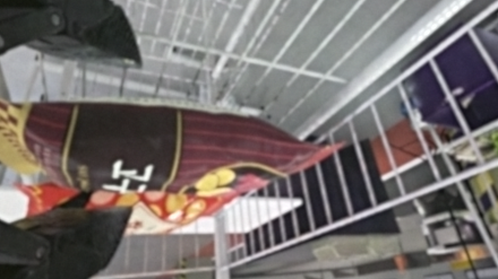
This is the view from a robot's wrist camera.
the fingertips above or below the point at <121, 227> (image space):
Above
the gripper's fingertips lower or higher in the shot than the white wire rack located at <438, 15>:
Lower
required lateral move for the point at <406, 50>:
Right
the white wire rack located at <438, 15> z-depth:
194 mm
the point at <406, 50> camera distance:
217 mm
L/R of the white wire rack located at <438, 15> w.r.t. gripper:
Right
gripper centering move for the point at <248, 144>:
66 mm right; 5 mm down
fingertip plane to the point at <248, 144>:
22 mm
